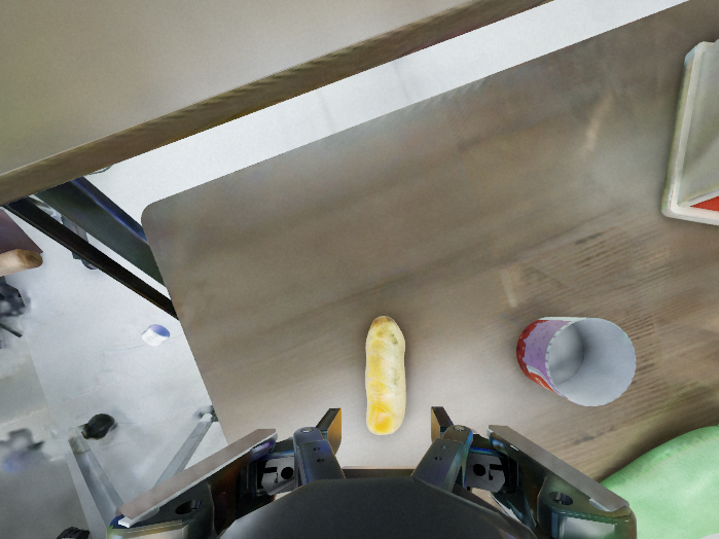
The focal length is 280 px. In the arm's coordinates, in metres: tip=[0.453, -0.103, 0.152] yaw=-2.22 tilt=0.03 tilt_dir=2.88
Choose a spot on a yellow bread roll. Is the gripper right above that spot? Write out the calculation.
Yellow bread roll: pixel (387, 330)
Spot straight below the gripper: (387, 395)
Offset right in the image ≈ 0.000 m
Offset up in the image ≈ 0.053 m
Image right, in the arm's axes = (cos(yaw), sin(yaw)) = (cos(-2.22), sin(-2.22)) = (-0.605, -0.797)
Image up, in the arm's axes = (-sin(yaw), cos(yaw)) = (0.797, -0.605)
Move = offset right × image right + offset up × image up = 0.000 × (-0.605, -0.797) + 0.053 × (0.797, -0.605) = (0.042, -0.032) m
New position = tip + move = (0.453, -0.103) + (0.042, -0.032) = (0.495, -0.135) m
Distance to move = √(0.042² + (-0.032)²) = 0.053 m
Lined up (within 0.02 m)? 0.053 ≥ 0.02, so no
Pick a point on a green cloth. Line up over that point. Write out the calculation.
Green cloth: pixel (709, 483)
Spot straight below the gripper: (387, 395)
Offset right in the image ≈ 0.255 m
Offset up in the image ≈ -0.066 m
Image right, in the arm's axes = (cos(yaw), sin(yaw)) = (cos(-2.22), sin(-2.22)) = (-0.605, -0.797)
Image up, in the arm's axes = (-sin(yaw), cos(yaw)) = (0.797, -0.605)
Move = offset right × image right + offset up × image up = 0.255 × (-0.605, -0.797) + (-0.066) × (0.797, -0.605) = (-0.207, -0.163) m
New position = tip + move = (0.453, -0.103) + (-0.207, -0.163) = (0.246, -0.266) m
Distance to move = √((-0.207)² + (-0.163)²) = 0.263 m
Lined up already (within 0.02 m)? 0.263 ≥ 0.02, so no
